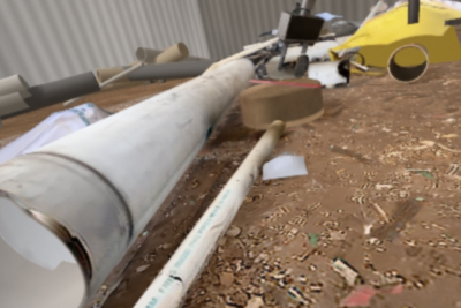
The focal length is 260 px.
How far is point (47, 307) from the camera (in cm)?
20.2
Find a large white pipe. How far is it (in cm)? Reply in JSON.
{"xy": [28, 260], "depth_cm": 22.7}
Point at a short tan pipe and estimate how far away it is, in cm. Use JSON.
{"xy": [407, 74], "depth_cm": 80.2}
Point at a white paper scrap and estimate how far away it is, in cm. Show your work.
Pixel: (293, 166)
Edges: (262, 169), (305, 163)
Apparent span = sqrt((305 - 262)^2 + (169 - 163)^2) = 43 px
Real span ≈ 5.9 cm
Depth = focal length * real span / apparent span = 260 * 5.9 / 43 = 35.7 cm
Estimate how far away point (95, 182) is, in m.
0.192
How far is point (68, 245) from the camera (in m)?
0.158
